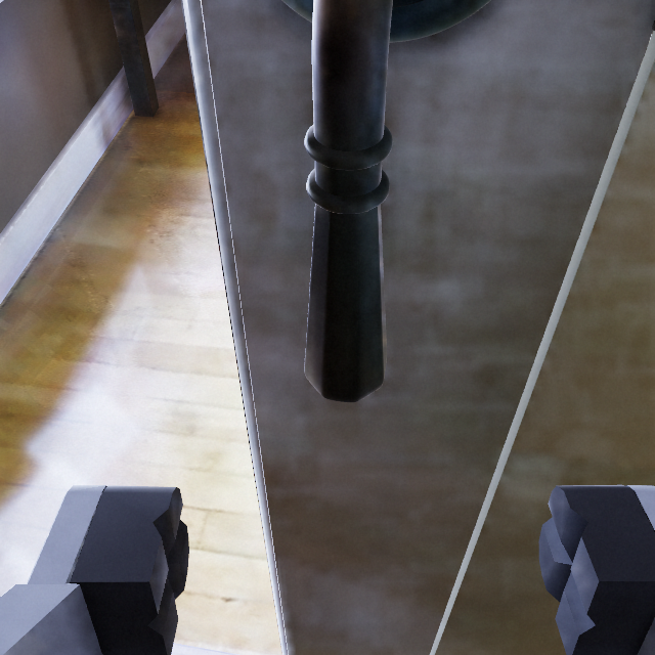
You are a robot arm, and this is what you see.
The range from the camera to the point at x=604, y=480 is 290 mm.
Of the point at x=285, y=253 and the point at x=352, y=39, the lower depth value goes to the point at x=352, y=39.
distance from the point at x=285, y=253 to the point at x=604, y=480 is roughly 175 mm
The distance separating the point at x=352, y=39 and the point at x=582, y=493 is roughly 76 mm.
